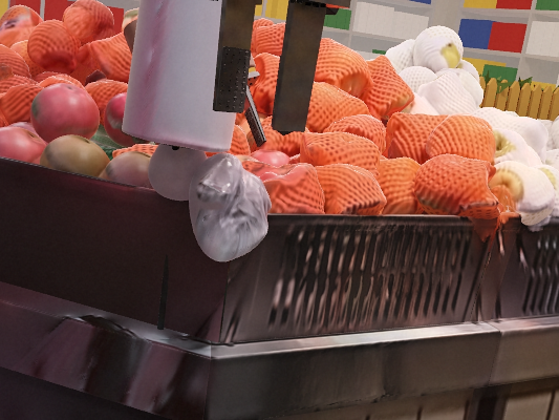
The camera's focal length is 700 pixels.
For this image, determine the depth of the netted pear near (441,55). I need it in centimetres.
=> 128.2 centimetres
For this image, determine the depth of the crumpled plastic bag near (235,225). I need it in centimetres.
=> 71.5 centimetres
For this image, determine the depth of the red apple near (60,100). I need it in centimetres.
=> 85.8 centimetres
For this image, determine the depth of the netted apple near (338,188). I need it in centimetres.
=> 83.3 centimetres
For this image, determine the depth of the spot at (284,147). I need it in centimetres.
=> 97.4 centimetres
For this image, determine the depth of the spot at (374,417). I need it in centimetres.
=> 90.0 centimetres
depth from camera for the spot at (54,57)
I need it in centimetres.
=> 122.1 centimetres
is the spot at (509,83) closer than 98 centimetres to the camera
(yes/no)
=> No
